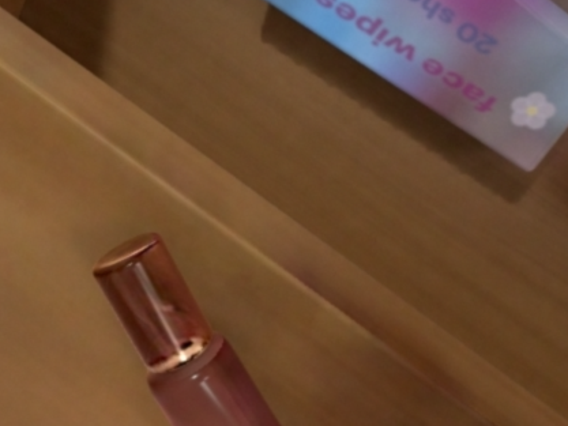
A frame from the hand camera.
Estimate how far from the lens pixel <188, 298> is. -> About 16.2cm from the camera.
Could you figure out which of pixel <454, 110> and pixel <236, 381> is farther away? -> I'd go with pixel <454, 110>.
Tell me if pixel <128, 255> is farther away than pixel <410, 10>. -> No
Tell me the distance from the viewpoint to pixel <529, 158>. -> It's about 45.9cm away.
Find the distance between pixel <548, 97> and the camera. -> 44.4cm.
